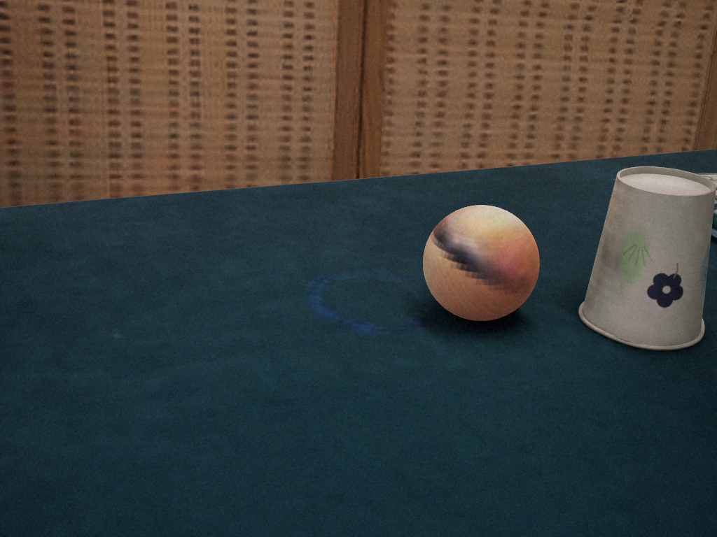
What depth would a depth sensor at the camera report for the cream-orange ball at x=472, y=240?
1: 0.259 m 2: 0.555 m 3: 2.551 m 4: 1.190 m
2
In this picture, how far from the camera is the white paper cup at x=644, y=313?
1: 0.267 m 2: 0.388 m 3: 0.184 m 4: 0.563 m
4
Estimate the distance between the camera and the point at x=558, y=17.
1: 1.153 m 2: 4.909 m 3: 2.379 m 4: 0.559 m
1
